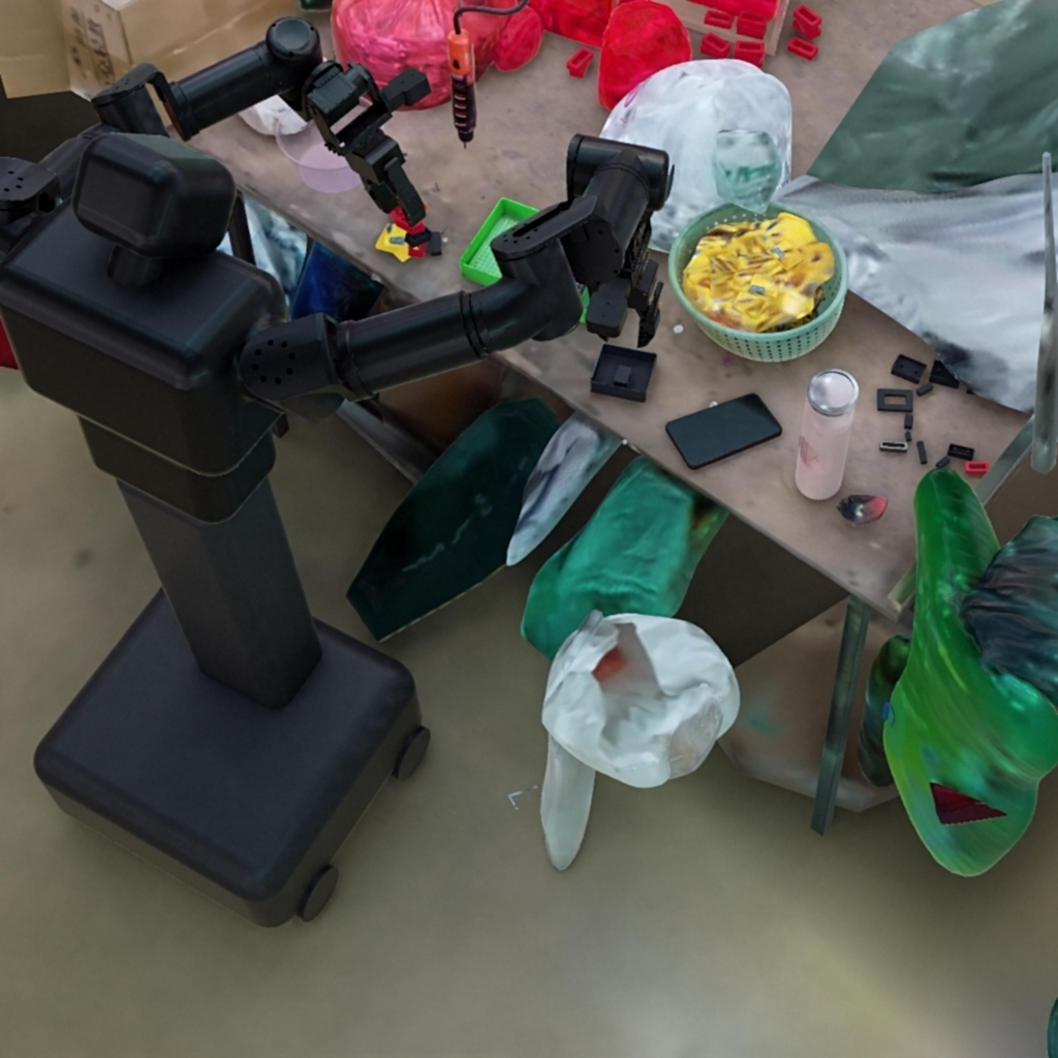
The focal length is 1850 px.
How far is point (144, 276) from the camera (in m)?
2.164
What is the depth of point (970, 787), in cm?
245.3
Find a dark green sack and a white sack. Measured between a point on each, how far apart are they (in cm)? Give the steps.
Dark green sack: pixel (478, 502), depth ≈ 315.6 cm
White sack: pixel (640, 723), depth ≈ 256.6 cm
Offset across the image ≈ 39.6 cm
Depth offset = 315.6 - 256.6 = 59.0 cm
Total distance = sqrt(offset across the image^2 + depth offset^2) = sqrt(39.6^2 + 59.0^2) = 71.1 cm
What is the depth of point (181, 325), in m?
2.130
